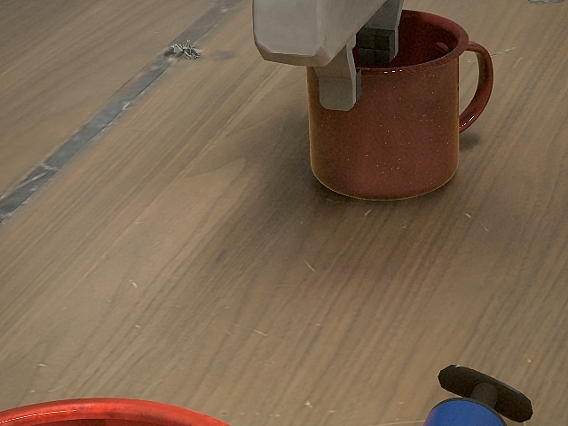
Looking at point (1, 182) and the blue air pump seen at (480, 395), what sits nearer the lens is the blue air pump seen at (480, 395).
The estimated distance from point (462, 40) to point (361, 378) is 228 millimeters.
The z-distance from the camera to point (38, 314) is 882 millimeters.
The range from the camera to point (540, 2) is 1232 millimeters.
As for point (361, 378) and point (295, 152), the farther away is point (295, 152).
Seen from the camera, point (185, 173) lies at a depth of 1017 millimeters.
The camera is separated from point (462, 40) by 961 millimeters.
